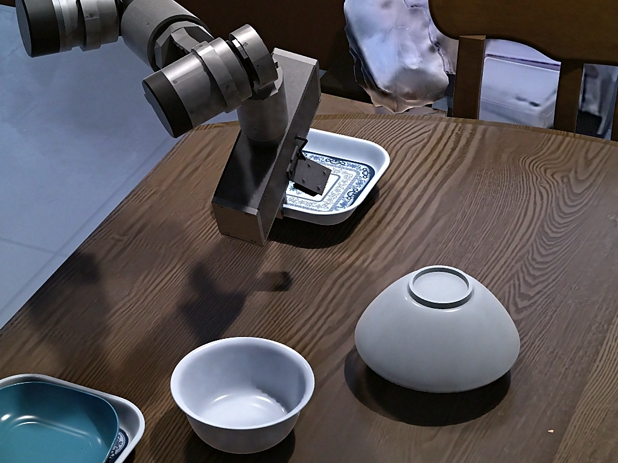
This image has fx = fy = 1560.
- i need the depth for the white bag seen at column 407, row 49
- 3.00 m.
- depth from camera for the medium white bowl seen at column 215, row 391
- 1.34 m.
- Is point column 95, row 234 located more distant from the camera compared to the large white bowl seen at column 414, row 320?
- Yes.
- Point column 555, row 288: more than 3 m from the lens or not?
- No.
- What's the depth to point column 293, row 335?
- 1.42 m.
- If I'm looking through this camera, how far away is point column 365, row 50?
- 3.01 m.
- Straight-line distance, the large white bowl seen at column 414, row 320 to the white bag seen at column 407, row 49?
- 1.74 m.
